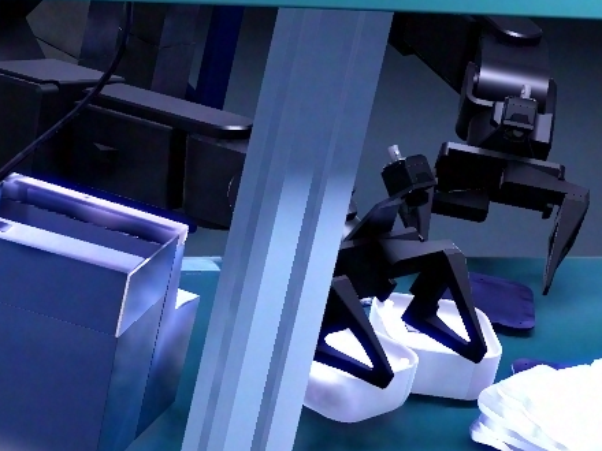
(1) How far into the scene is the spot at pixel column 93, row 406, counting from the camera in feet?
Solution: 7.8
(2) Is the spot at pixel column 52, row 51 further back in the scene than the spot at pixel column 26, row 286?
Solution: Yes.
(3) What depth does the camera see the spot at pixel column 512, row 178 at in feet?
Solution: 9.5
